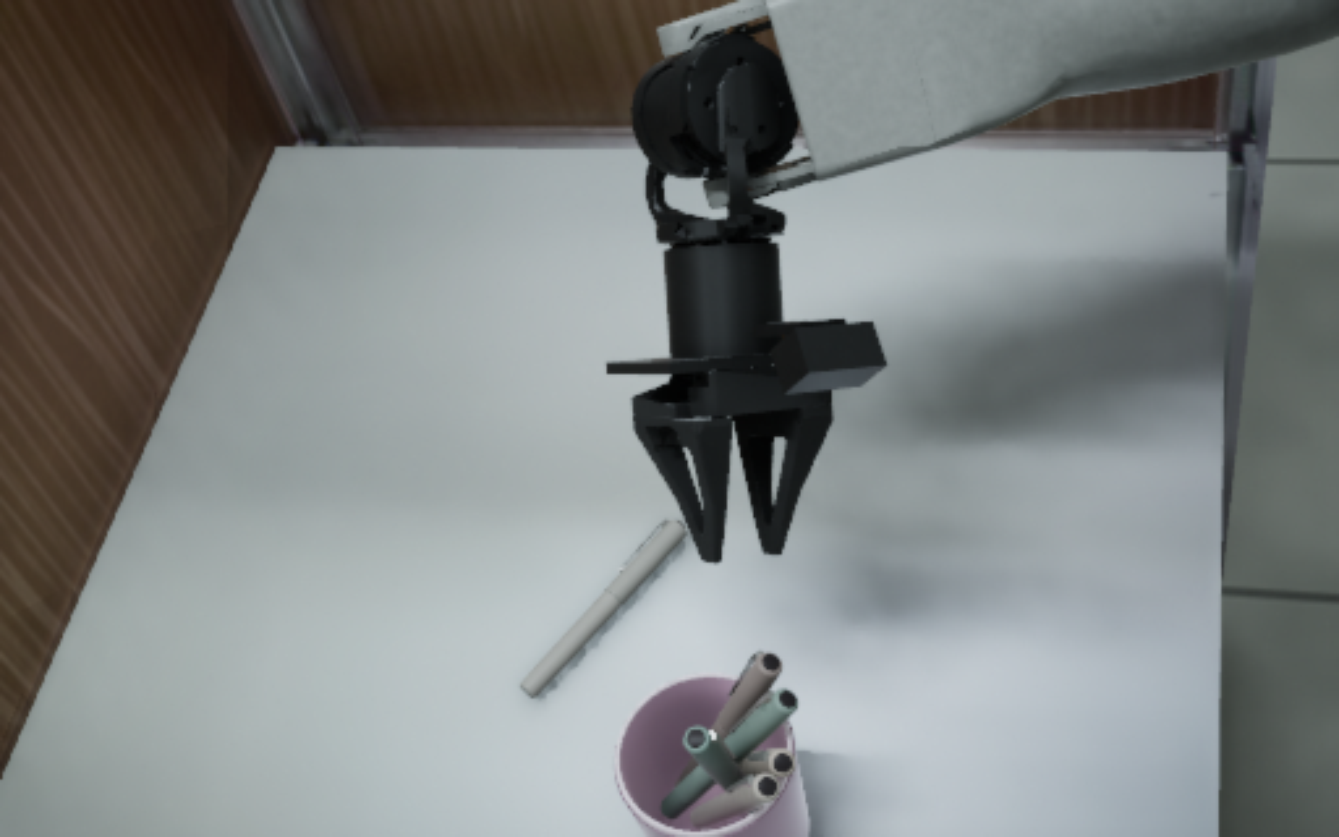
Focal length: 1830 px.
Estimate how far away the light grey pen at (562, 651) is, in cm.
108.4
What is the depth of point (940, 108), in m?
0.836
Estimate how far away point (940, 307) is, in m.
1.181
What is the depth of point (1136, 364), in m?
1.125
